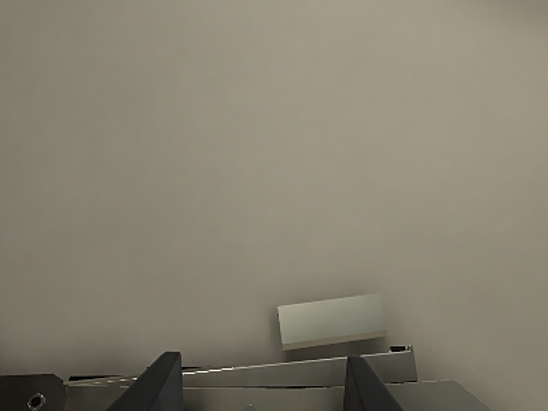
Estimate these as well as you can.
Would moving the gripper 13 millimetres in its pointing direction leave it still before the silver staple strip? Write 1 for yes and 0 for no. Answer: 1
Determine if the silver staple strip is positioned left of the end effector. Write 1 for yes and 0 for no. Answer: 0
Forward distance along the tool axis, fingertips to the point at (348, 323)? Answer: 26 millimetres
The gripper must shift which way to line up with the point at (348, 323), left or right? Answer: right
